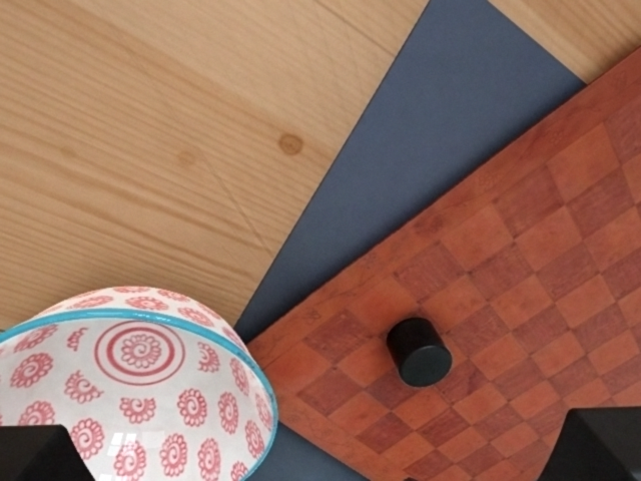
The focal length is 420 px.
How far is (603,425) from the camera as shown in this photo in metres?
0.046

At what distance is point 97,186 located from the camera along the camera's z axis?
17.5cm

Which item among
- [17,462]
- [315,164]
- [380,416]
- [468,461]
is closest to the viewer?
[17,462]

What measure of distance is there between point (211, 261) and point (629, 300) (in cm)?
24.4

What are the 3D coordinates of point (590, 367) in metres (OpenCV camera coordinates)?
(0.179, 0.084, 0.281)

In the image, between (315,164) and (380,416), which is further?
(380,416)

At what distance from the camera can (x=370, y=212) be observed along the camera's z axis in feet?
0.654

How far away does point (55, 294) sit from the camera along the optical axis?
0.196m

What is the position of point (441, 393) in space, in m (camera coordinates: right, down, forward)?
(0.076, 0.097, 0.269)

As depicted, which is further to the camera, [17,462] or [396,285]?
[396,285]

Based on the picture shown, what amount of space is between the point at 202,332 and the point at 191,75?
0.095m

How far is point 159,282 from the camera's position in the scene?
0.202m

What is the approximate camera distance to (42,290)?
19.4cm

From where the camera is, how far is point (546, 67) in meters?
0.179

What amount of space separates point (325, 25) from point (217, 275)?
11.9cm

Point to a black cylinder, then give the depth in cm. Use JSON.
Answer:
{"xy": [414, 349], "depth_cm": 21.3}

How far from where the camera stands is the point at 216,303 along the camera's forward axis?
0.698ft

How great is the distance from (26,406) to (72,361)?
2.4cm
